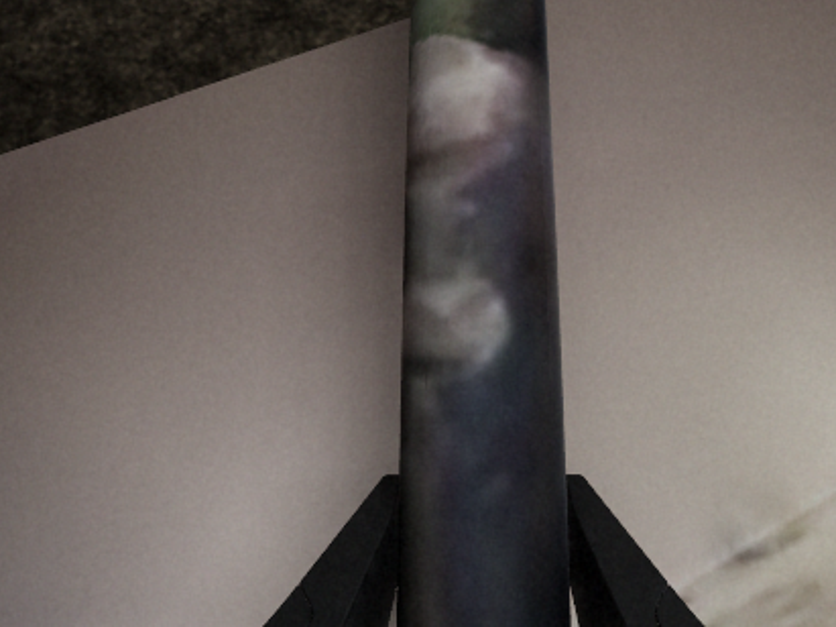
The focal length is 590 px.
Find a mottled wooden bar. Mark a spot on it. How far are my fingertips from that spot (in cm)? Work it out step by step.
Where the fingertips would meet: pixel (475, 491), depth ≈ 13.3 cm
Mottled wooden bar: pixel (474, 373), depth ≈ 11.4 cm
Forward = object depth − fingertip depth = 11.4 − 13.3 = -1.9 cm
Right of the fingertips ≈ 0.0 cm
Down from the fingertips ≈ -2.9 cm
Straight-line distance = √(forward² + right² + down²) = √((-1.9)² + 0.0² + (-2.9)²) = 3.5 cm
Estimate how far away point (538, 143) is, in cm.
13.5
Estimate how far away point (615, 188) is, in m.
0.194
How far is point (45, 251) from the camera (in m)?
0.187
